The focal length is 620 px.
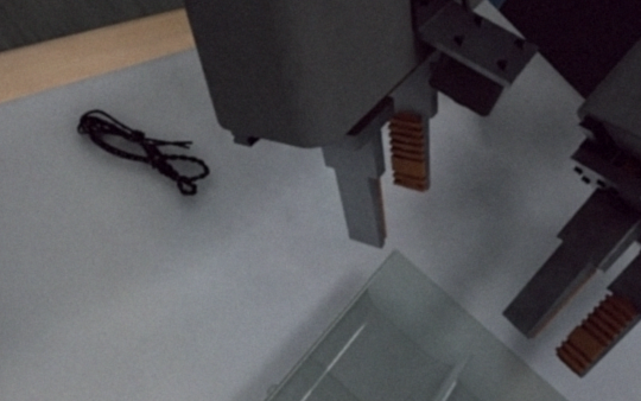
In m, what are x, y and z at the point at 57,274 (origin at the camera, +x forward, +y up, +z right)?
(0.278, -0.033, -0.116)

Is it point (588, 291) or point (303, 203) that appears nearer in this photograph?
point (303, 203)

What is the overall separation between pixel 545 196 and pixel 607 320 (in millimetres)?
146

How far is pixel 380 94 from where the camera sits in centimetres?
19.5

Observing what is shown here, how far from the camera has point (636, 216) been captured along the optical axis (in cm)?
23.9

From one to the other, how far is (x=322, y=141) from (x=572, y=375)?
244mm

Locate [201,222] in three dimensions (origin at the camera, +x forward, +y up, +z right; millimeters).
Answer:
(317, -11, -60)

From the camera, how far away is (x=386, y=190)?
0.371m

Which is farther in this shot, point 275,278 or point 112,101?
point 112,101

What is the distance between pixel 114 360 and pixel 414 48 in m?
0.178

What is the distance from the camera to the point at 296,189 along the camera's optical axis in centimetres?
34.9

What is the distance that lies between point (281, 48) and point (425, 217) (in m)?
0.226

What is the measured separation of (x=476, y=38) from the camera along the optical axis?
8.09 inches

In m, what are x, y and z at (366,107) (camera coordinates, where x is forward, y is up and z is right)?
(0.189, 0.028, 0.014)

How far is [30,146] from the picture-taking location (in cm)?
30.8

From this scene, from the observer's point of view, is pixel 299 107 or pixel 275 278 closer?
pixel 299 107

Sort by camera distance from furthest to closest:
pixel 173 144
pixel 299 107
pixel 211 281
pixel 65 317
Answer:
pixel 173 144, pixel 211 281, pixel 65 317, pixel 299 107

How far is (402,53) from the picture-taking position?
7.91 inches

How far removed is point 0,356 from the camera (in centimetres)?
25.2

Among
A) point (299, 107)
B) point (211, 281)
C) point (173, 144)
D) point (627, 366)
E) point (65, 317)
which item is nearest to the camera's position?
point (299, 107)

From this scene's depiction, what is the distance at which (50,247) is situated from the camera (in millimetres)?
284

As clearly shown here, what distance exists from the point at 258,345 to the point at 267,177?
0.098 meters

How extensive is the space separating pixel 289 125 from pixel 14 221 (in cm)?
17.1
